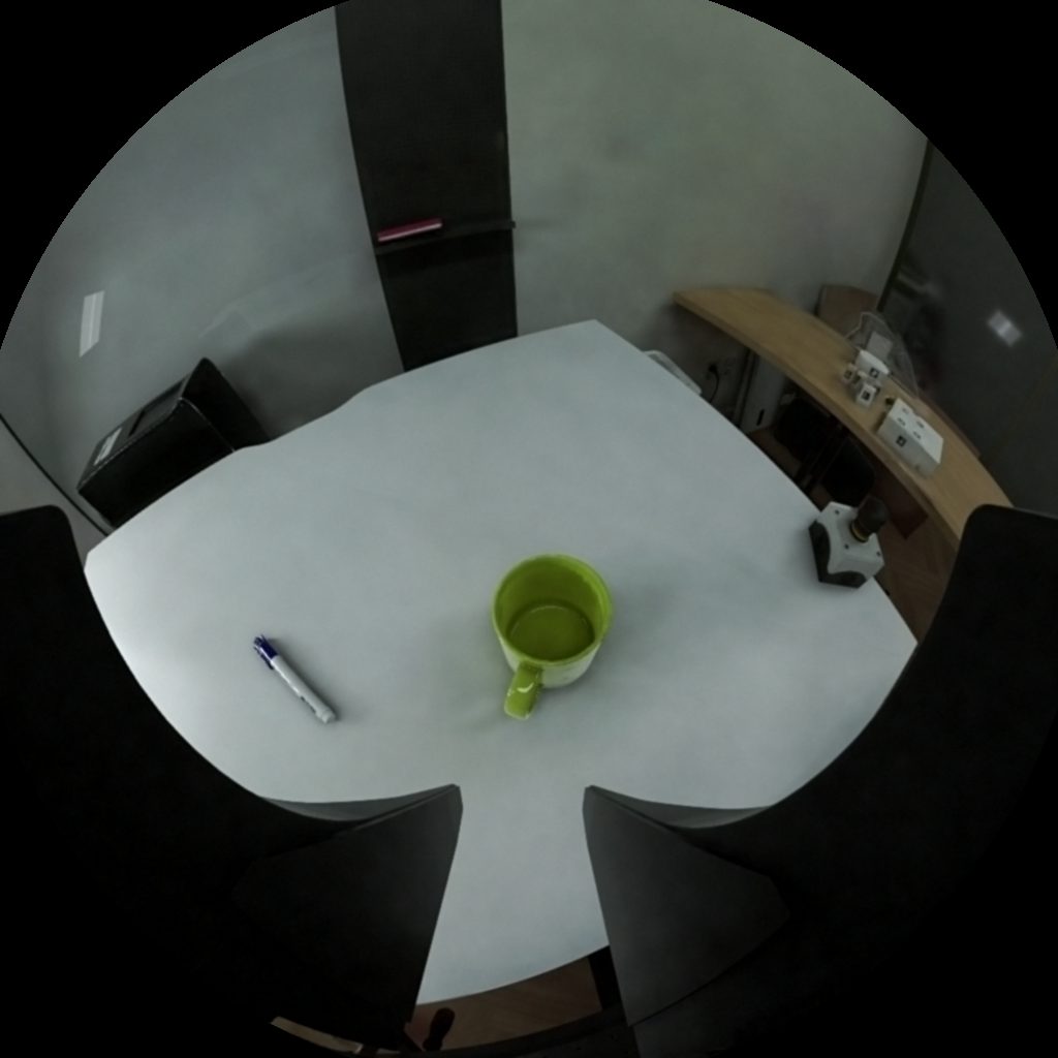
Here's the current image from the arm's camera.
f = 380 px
far object the green mug vs the white box @ (921, 449) = the white box
the green mug - width = 7.5 centimeters
the emergency stop button box @ (833, 533) depth value = 34.8 centimeters
the white marker @ (303, 692) z distance from camera = 30.3 centimeters
